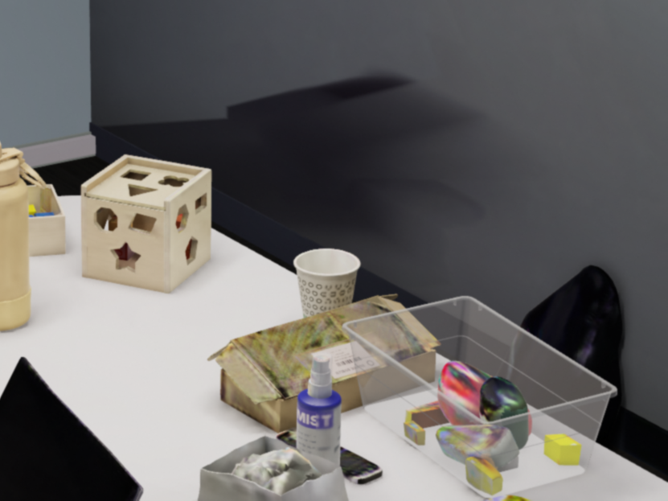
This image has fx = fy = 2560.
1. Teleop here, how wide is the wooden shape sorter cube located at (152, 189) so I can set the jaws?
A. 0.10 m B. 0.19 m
B. 0.19 m
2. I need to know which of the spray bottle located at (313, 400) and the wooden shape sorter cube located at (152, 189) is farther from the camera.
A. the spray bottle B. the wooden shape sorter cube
B. the wooden shape sorter cube
